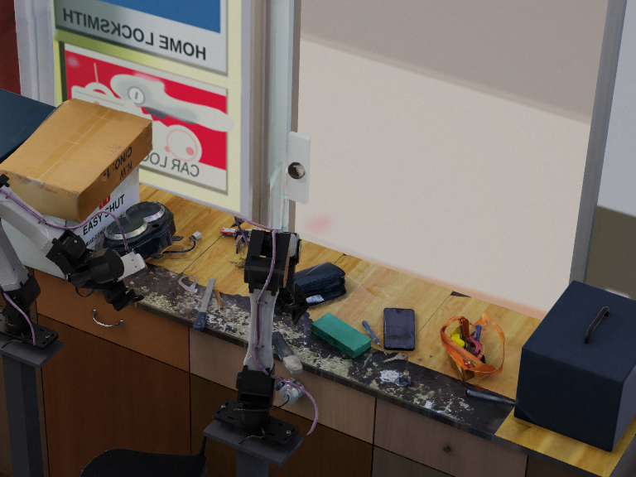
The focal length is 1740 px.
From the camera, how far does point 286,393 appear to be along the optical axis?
4319mm

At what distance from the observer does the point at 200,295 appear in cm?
450.7

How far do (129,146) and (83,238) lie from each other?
268mm

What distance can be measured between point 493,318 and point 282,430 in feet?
2.408

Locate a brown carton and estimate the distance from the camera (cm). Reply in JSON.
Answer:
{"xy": [93, 148], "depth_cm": 451.2}

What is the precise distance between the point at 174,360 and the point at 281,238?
2.464ft

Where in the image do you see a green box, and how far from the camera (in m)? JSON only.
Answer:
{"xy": [358, 344], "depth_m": 4.304}

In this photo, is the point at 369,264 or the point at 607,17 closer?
the point at 369,264

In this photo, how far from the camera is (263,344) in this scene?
393.9 cm

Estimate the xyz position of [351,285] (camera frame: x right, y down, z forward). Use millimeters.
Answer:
(88, 122, 4559)

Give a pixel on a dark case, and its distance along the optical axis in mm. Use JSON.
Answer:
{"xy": [598, 325], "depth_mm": 4094}

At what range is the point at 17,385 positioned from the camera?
434.9 centimetres

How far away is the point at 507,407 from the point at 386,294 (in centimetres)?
51.7

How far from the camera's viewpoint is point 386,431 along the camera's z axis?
4.273 metres

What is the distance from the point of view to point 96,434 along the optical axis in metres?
4.851

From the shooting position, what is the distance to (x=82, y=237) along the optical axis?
4535 mm

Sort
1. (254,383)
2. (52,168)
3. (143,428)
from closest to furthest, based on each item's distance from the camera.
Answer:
(254,383)
(52,168)
(143,428)

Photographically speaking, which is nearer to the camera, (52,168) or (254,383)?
(254,383)

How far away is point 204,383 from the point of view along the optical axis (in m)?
4.520

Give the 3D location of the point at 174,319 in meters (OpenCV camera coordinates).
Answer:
(-0.365, 0.205, 4.436)

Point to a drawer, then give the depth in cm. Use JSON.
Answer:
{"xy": [456, 445], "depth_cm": 417.6}
